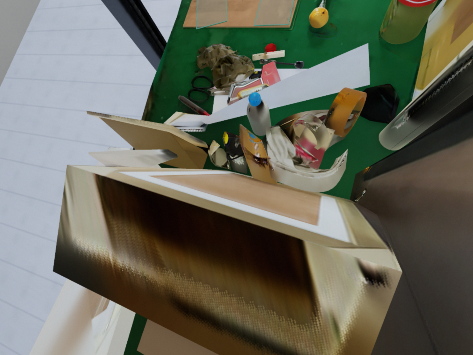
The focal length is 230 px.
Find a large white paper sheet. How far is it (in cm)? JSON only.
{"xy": [333, 73], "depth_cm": 46.7}
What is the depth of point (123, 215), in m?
0.225
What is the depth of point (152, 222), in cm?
21.5
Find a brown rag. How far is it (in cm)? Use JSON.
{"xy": [219, 56], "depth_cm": 64.3}
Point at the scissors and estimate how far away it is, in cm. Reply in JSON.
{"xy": [224, 91], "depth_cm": 64.0}
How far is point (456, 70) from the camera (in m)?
0.325
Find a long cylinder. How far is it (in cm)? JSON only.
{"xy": [430, 101], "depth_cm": 37.4}
